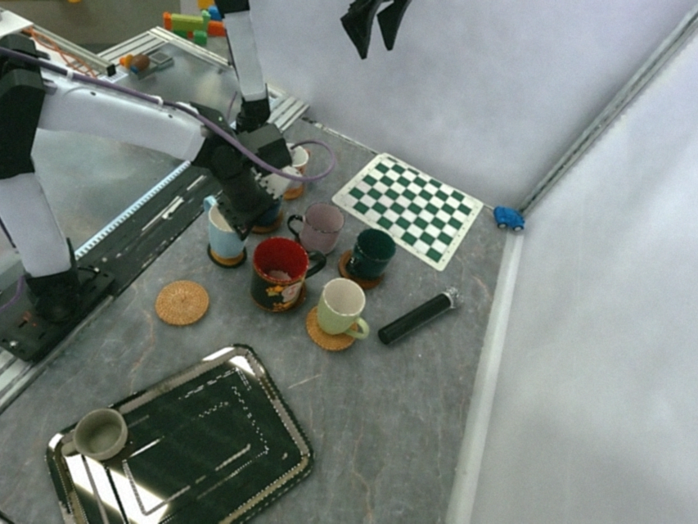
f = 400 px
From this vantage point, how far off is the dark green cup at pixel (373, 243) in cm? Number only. 92.9
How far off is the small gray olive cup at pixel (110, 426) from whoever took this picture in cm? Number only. 61.0
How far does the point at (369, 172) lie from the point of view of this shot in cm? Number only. 115.8
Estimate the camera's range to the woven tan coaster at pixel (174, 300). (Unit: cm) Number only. 76.1
